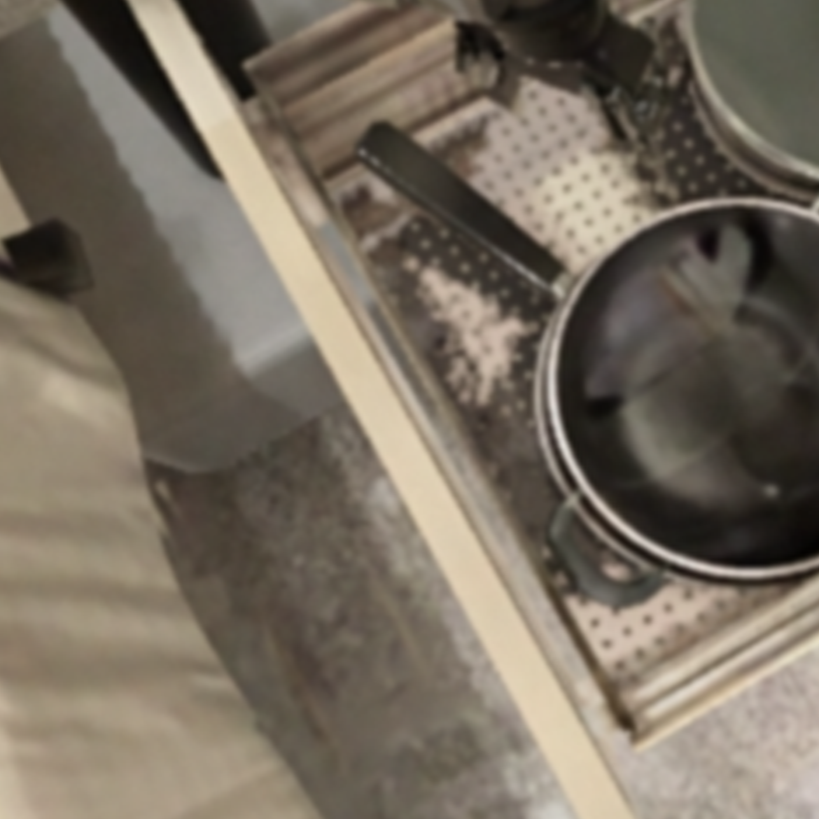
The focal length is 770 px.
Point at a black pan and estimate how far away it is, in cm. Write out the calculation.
Position in the image: (684, 369)
Opposite edges: (710, 201), (758, 573)
Span in pixels = sqrt((758 - 710)^2 + (573 - 201)^2) = 375 px
Actual span ≈ 22.5 cm
Depth = focal length * actual span / span in pixels = 770 * 22.5 / 375 = 46.2 cm
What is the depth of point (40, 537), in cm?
42.0
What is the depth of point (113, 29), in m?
0.566
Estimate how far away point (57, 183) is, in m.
0.784
